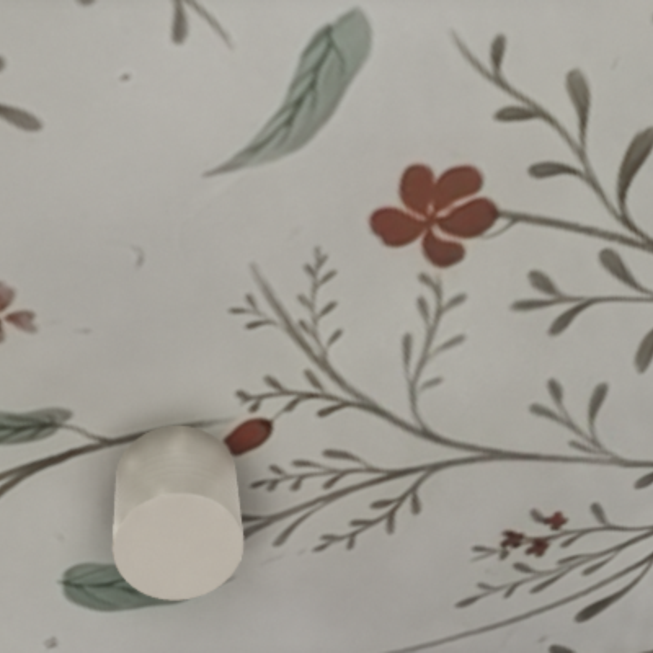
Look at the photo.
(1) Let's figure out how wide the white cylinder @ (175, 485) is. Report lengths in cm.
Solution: 1.9 centimeters.
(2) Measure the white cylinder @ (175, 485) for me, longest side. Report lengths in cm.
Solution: 2.8 centimeters.
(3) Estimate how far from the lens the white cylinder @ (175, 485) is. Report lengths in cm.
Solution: 17.4 centimeters.
